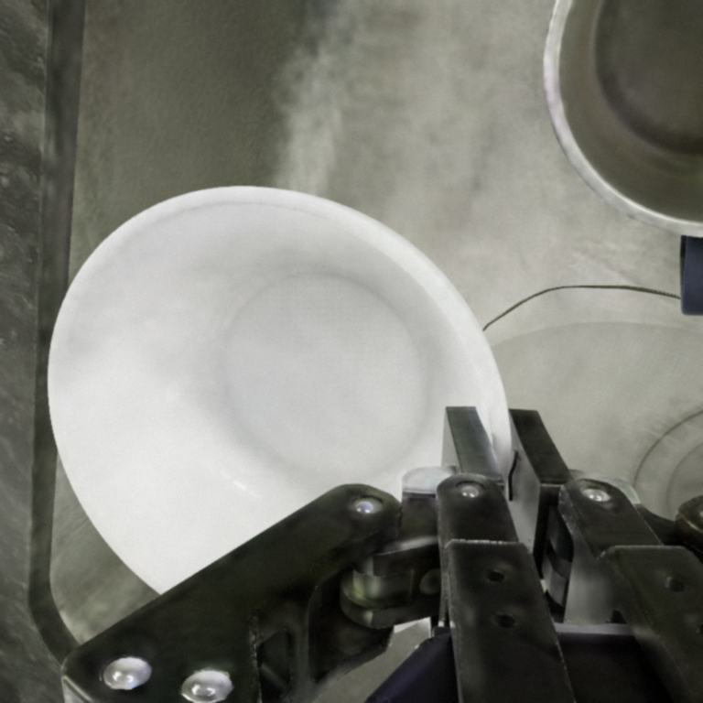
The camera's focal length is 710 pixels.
Find the real distance, not the image one, between the spot at pixel (350, 220) and the spot at pixel (213, 262). Give it in centimeters. No need to be exact. Say it as you would aloud. Six centimetres
At what distance from the camera does the spot at pixel (106, 352) appear? Give it in centimeters. No need to be exact. Say it as you would aloud. Nineteen centimetres
Kindly provide the distance between the spot at pixel (229, 21) and the spot at pixel (70, 350). Give it in centimeters. No need to be exact. Say it as you would aloud. Fourteen centimetres
Could you estimate how far the spot at pixel (470, 244) is from the camera? Give it in centimeters. No need to be exact. Say it as you would aloud. Thirty-one centimetres
Estimate the camera's range to the spot at pixel (213, 262). Give it in centimeters. No need to be exact. Say it as you would aloud. Twenty centimetres
How far into the scene is the spot at pixel (229, 21), counting from the camera? Give it in centimeters. No need to be exact. Say it as you would aloud. Twenty-five centimetres
